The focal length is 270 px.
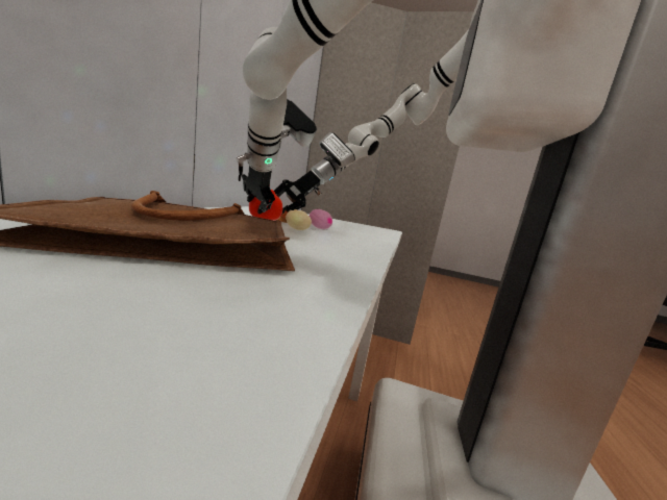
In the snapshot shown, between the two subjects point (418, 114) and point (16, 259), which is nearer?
point (16, 259)

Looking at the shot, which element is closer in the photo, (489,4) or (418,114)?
(489,4)

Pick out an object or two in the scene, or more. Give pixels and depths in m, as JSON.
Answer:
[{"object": "brown handbag", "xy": [237, 246], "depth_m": 0.353}]

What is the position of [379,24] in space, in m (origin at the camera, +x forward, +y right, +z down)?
(1.393, 0.224, -1.153)

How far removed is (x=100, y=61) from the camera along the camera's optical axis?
49.4 cm

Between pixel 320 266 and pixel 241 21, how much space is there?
89.0 cm

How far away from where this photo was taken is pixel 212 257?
33.0 cm

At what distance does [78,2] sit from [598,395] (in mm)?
1099

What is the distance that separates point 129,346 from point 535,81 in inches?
21.65

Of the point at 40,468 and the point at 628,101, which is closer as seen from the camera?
the point at 40,468

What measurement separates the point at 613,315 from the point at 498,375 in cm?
20.1

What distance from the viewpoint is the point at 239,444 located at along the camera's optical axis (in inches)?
4.48

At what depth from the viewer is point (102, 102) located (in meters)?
0.511

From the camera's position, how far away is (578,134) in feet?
1.447

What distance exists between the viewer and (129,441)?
106mm

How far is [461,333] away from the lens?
1.989 metres

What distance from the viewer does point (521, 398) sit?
489mm

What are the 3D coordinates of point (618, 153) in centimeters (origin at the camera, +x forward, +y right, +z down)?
(40.3, 39.5, -13.5)
